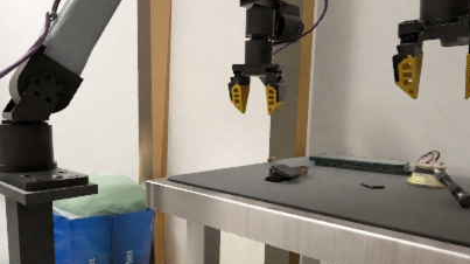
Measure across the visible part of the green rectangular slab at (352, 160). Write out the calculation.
Actual size ≈ 17.6 cm
Edge pixels: (309, 156), (407, 165)
Apparent size = √((407 − 309)² + (165 − 156)²) = 98 px
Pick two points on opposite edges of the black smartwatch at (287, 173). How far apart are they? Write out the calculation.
Actual size ≈ 4.2 cm
Edge pixels: (271, 165), (296, 178)
Apparent size = √((296 − 271)² + (178 − 165)²) = 28 px
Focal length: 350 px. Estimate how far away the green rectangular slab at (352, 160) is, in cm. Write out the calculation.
Distance = focal length × actual size / apparent size = 350 × 17.6 / 98 = 62.9 cm
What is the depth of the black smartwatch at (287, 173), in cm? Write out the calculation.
Distance = focal length × actual size / apparent size = 350 × 4.2 / 28 = 52.5 cm
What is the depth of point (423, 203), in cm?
39.9
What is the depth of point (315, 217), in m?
0.341
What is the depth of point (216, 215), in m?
0.417
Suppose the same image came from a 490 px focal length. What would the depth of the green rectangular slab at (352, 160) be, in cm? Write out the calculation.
Distance = focal length × actual size / apparent size = 490 × 17.6 / 98 = 88.0 cm
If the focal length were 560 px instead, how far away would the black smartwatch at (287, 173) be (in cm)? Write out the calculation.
Distance = focal length × actual size / apparent size = 560 × 4.2 / 28 = 84.0 cm
